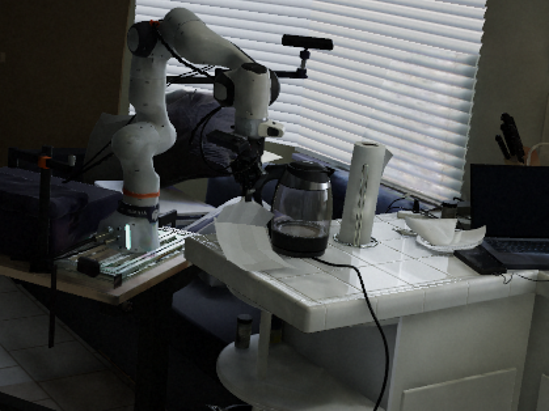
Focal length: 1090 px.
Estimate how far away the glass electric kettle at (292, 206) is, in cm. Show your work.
Actual span ~ 24.0 cm
Opposite edges: (289, 252), (295, 161)
Span in pixels = sqrt((295 - 289)**2 + (252 - 161)**2) = 91 px
Depth = focal length * actual span / span in pixels = 1090 * 24.0 / 91 = 287.5 cm
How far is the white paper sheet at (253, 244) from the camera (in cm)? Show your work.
Actual span ~ 19.3 cm
Opposite edges: (234, 204), (265, 269)
Span in pixels = sqrt((265 - 234)**2 + (269 - 204)**2) = 72 px
Depth = focal length * actual span / span in pixels = 1090 * 19.3 / 72 = 292.2 cm
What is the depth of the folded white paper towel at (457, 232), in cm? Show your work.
Actual span ~ 20.1 cm
Opposite edges: (412, 230), (484, 234)
Span in pixels = sqrt((484 - 412)**2 + (234 - 230)**2) = 72 px
Depth = focal length * actual span / span in pixels = 1090 * 20.1 / 72 = 304.3 cm
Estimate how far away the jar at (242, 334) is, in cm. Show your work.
Actual span ~ 7.7 cm
Opposite edges: (241, 349), (244, 323)
Span in pixels = sqrt((244 - 241)**2 + (349 - 323)**2) = 26 px
Depth = focal length * actual span / span in pixels = 1090 * 7.7 / 26 = 322.8 cm
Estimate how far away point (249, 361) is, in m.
2.98
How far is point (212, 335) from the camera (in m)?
3.62
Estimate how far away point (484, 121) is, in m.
3.89
